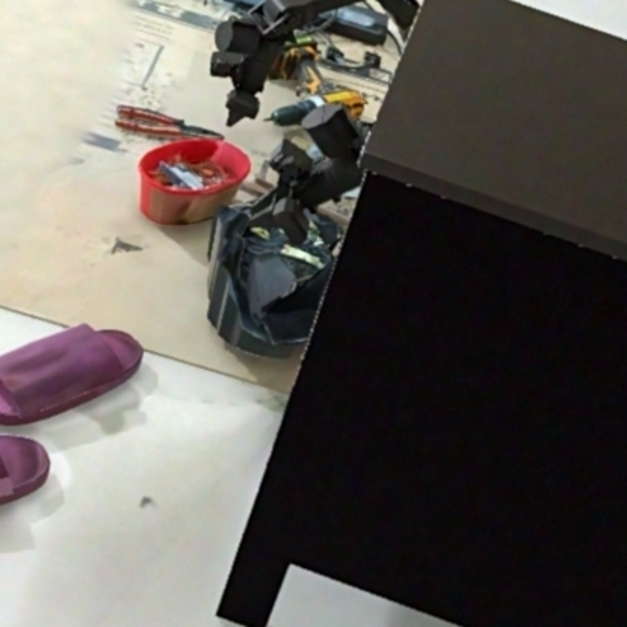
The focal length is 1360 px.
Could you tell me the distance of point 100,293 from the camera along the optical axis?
86.76 inches

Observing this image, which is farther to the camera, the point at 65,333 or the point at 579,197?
the point at 65,333

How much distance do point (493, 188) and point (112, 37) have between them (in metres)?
1.694

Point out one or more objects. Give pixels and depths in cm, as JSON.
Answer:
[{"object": "red plastic container", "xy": [150, 198], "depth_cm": 234.9}]

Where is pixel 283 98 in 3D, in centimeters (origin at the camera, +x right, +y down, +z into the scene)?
(-6.3, -44.9, 282.9)

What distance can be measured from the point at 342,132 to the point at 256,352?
15.89 inches

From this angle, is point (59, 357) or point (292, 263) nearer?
point (59, 357)

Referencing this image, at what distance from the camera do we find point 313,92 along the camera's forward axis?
2781mm

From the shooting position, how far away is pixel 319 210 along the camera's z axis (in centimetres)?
250.3

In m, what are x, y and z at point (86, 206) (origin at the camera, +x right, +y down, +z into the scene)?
(-0.397, -0.187, 2.373)

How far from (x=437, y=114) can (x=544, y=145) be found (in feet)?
0.386

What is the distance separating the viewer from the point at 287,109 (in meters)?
2.694

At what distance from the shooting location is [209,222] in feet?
7.965

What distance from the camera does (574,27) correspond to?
5.477 ft

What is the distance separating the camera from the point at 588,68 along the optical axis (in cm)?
159.1

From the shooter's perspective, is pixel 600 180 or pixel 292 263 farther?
pixel 292 263

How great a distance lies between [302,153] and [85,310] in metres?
0.448

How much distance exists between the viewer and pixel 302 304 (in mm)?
2165
